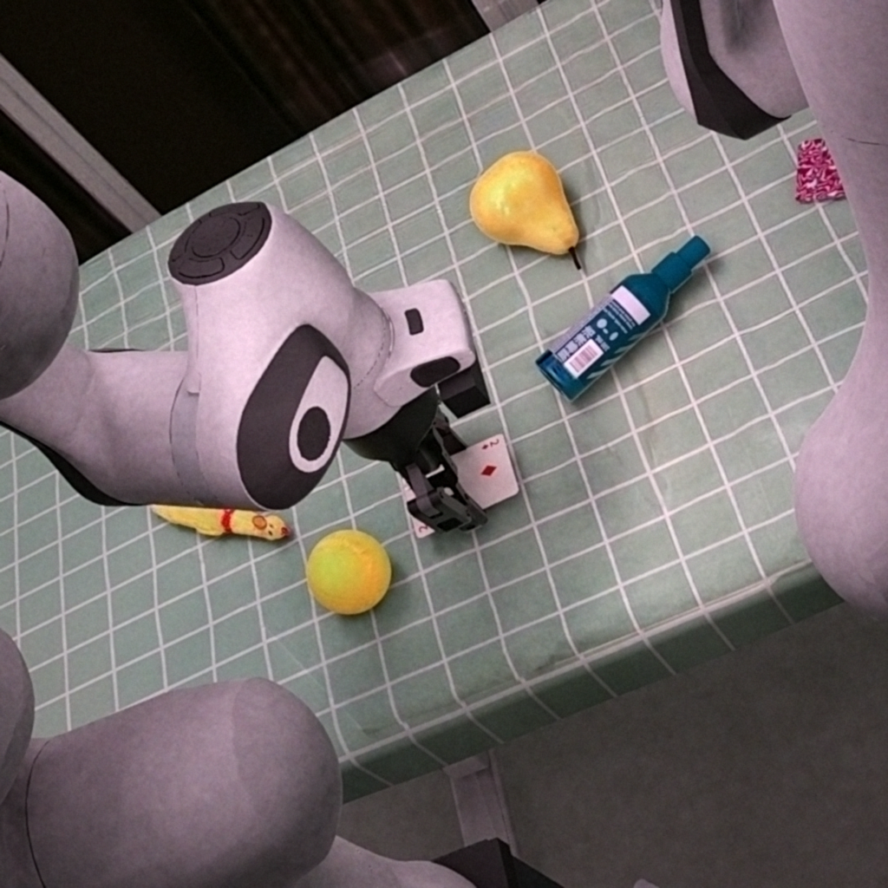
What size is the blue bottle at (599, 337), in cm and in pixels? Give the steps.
True size ≈ 13.6 cm
Opposite edges: (550, 383), (684, 260)
Size in the image = sqrt((684 - 550)^2 + (383 - 260)^2) = 182 px
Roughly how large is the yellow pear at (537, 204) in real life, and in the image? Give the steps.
True size ≈ 8.3 cm
Opposite edges: (476, 182), (573, 217)
Size in the image = sqrt((573 - 476)^2 + (217 - 182)^2) = 103 px
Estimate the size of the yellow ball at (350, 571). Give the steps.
True size ≈ 6.3 cm
Opposite edges: (306, 571), (391, 571)
Size in the image = 391 - 306 = 85 px
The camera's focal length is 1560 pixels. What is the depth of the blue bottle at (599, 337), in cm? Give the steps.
Distance from the camera = focal length * true size / size in the image = 1560 * 13.6 / 182 = 116.6 cm
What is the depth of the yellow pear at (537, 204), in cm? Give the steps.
Distance from the camera = focal length * true size / size in the image = 1560 * 8.3 / 103 = 125.7 cm
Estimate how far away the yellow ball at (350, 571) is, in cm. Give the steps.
Distance from the camera = focal length * true size / size in the image = 1560 * 6.3 / 85 = 115.6 cm
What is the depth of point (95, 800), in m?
0.71
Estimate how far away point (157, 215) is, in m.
1.78
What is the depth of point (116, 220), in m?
1.76
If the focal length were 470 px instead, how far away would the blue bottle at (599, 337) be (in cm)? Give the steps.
Distance from the camera = focal length * true size / size in the image = 470 * 13.6 / 182 = 35.1 cm
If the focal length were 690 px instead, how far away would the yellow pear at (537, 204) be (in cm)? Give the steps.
Distance from the camera = focal length * true size / size in the image = 690 * 8.3 / 103 = 55.6 cm
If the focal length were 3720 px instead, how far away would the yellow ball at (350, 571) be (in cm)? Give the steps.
Distance from the camera = focal length * true size / size in the image = 3720 * 6.3 / 85 = 275.7 cm
